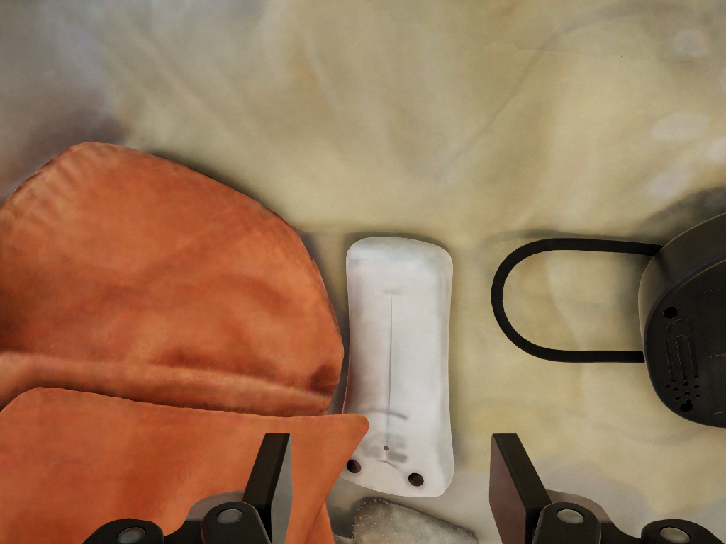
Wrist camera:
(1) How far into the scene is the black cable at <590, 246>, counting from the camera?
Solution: roughly 26.7 cm
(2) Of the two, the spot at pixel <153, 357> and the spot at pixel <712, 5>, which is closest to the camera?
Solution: the spot at pixel <712, 5>
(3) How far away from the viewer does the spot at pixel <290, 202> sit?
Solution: roughly 26.4 cm
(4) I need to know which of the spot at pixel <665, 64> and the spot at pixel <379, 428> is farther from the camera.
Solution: the spot at pixel <379, 428>
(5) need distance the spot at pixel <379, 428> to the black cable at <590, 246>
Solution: roughly 12.9 cm
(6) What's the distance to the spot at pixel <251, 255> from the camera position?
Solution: roughly 25.6 cm
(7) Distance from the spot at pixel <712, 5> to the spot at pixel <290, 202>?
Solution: roughly 16.2 cm
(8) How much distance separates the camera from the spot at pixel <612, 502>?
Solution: roughly 35.0 cm
